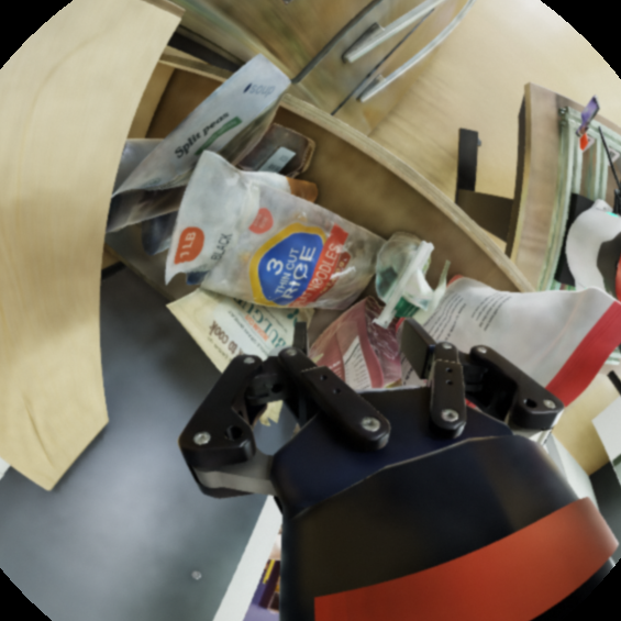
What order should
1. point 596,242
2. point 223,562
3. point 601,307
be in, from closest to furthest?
point 601,307 → point 223,562 → point 596,242

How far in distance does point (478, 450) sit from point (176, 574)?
1.018 feet

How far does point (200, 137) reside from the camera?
16.5 centimetres

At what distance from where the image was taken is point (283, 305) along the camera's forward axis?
1.047ft

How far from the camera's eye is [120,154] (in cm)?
7.7

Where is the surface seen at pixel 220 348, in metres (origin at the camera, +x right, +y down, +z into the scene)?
(-0.097, 0.041, 0.279)

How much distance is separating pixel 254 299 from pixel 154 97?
393 millimetres

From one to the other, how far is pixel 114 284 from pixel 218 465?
0.418 metres

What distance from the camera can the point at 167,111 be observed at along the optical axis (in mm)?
328

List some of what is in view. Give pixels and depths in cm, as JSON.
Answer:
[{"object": "noodle bag", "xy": [279, 254], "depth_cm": 28.1}]

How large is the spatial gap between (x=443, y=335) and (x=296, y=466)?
26.6cm

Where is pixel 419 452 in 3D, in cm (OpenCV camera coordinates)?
(3.1, 4.0, 6.6)

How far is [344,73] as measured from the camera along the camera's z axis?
1.127ft

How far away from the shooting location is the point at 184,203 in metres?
0.200

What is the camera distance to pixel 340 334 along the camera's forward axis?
0.362 m

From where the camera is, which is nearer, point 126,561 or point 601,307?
point 601,307

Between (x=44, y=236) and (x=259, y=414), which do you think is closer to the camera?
(x=44, y=236)

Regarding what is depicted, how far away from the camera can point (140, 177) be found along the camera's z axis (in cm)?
17.7
